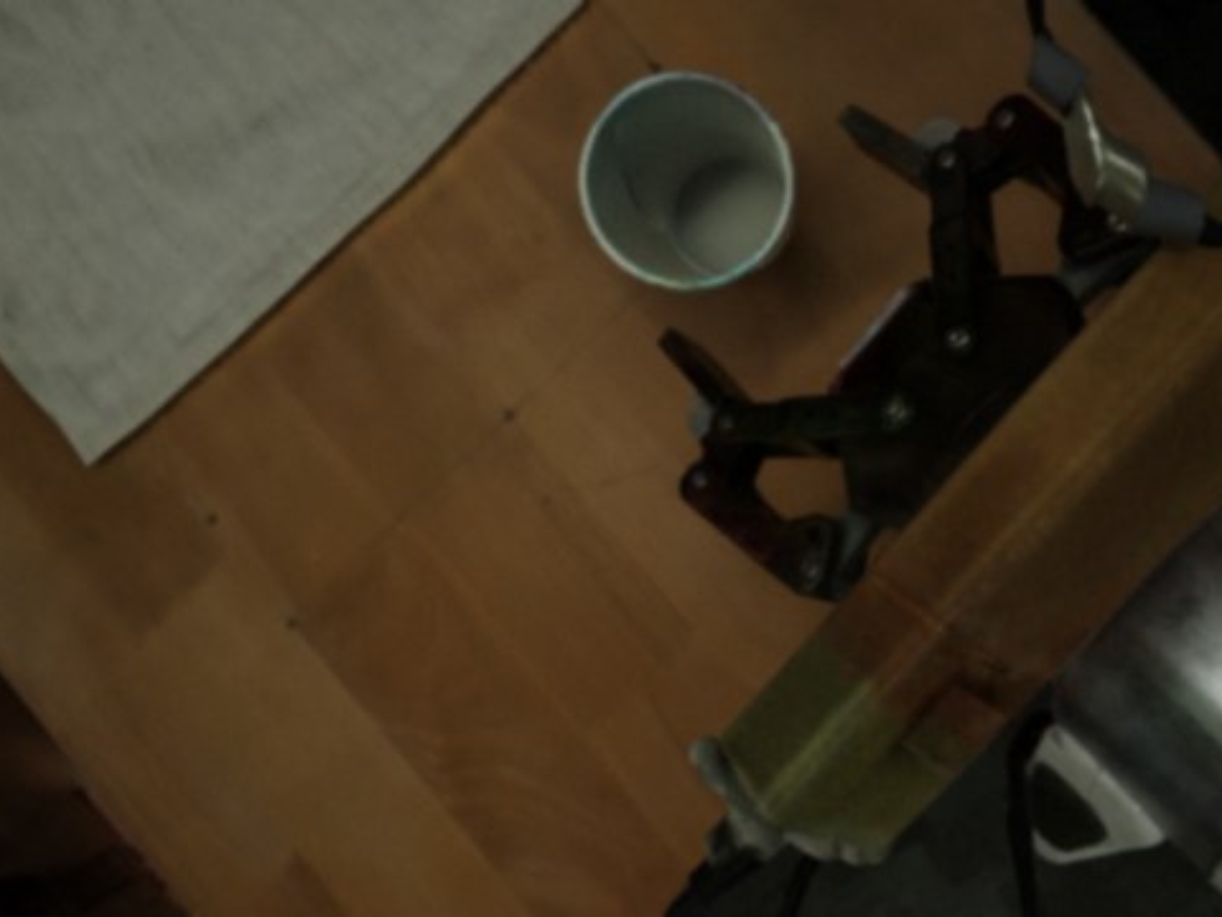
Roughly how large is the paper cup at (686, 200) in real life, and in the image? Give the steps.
Actual span ~ 7.3 cm
Opposite edges: (686, 71), (686, 289)
Span in the image = 289 - 71 = 218 px
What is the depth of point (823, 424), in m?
0.275
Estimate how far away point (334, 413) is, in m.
0.460
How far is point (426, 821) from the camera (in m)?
0.467
